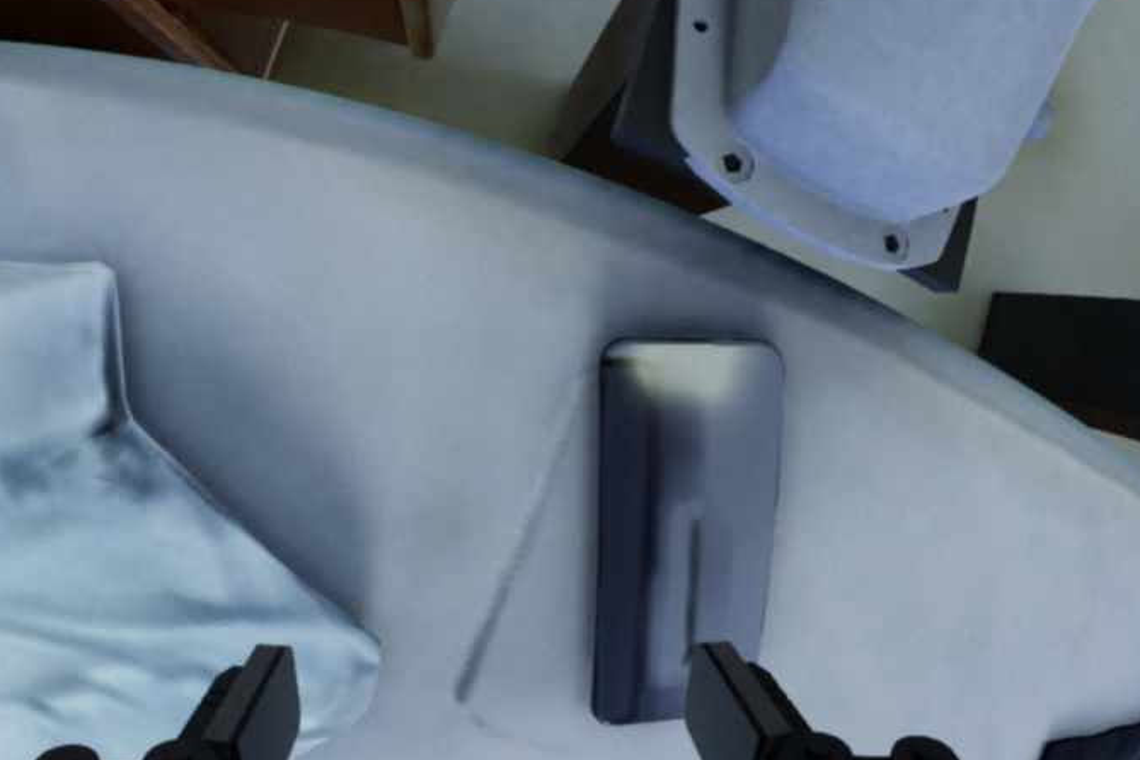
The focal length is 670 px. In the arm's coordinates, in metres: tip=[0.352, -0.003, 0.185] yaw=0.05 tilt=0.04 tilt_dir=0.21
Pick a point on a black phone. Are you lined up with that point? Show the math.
Black phone: at (704, 469)
Spot straight below the gripper: (473, 503)
Error right in the image ≈ 0.090 m
Error up in the image ≈ 0.018 m
Image right, in the arm's axes = (cos(yaw), sin(yaw)) = (cos(0.05), sin(0.05)) = (0.999, 0.050)
Image up, in the arm's axes = (-sin(yaw), cos(yaw)) = (-0.050, 0.999)
Move = error right · image right + error up · image up = 0.090 · (0.999, 0.050) + 0.018 · (-0.050, 0.999) = (0.089, 0.022) m
Goal = tip + move = (0.352, -0.003) + (0.089, 0.022) = (0.441, 0.019) m
Length of the move = √(0.089² + 0.022²) = 0.092 m
Lined up (within 0.02 m)? 0.092 ≥ 0.02, so no
